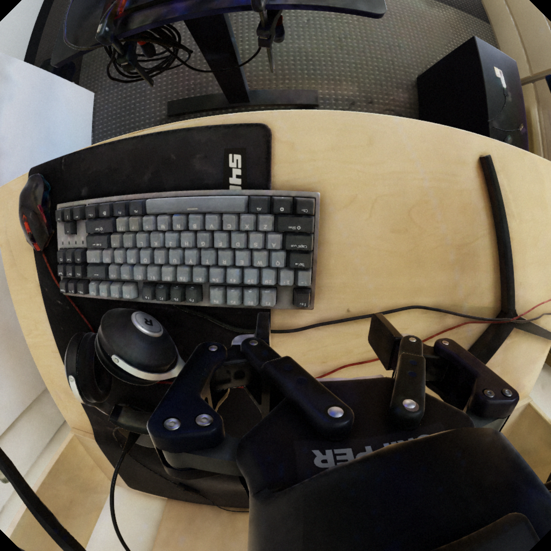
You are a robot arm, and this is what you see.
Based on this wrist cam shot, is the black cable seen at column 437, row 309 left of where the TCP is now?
No.

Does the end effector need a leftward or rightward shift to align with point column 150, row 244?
Left.

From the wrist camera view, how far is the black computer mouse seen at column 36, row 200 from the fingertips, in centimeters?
Roughly 41.1 cm.

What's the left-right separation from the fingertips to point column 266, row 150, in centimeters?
Left by 4.0 cm.

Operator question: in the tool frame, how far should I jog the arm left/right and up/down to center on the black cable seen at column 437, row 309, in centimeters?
Right by 20.7 cm, then down by 5.7 cm.

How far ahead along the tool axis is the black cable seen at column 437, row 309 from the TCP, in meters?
Roughly 0.141 m.

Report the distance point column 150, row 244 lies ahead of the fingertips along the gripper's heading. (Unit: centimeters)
Roughly 11.2 cm.

